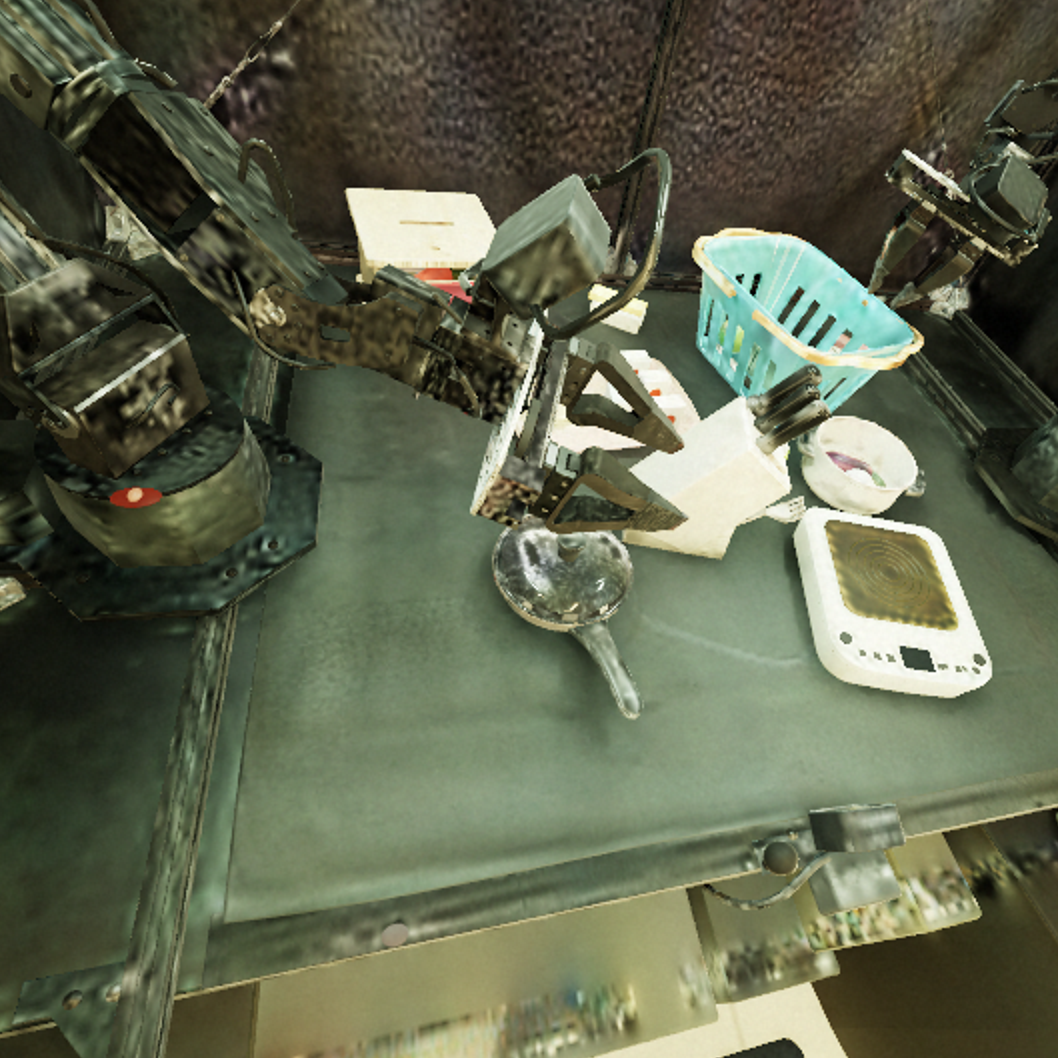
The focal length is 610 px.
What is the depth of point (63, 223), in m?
0.599
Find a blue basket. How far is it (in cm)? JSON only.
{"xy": [875, 321], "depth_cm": 71.9}
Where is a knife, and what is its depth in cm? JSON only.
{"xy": [779, 439], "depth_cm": 47.8}
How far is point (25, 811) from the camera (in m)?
0.360
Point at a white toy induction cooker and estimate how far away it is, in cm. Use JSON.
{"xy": [889, 603], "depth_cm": 55.2}
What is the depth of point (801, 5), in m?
0.673
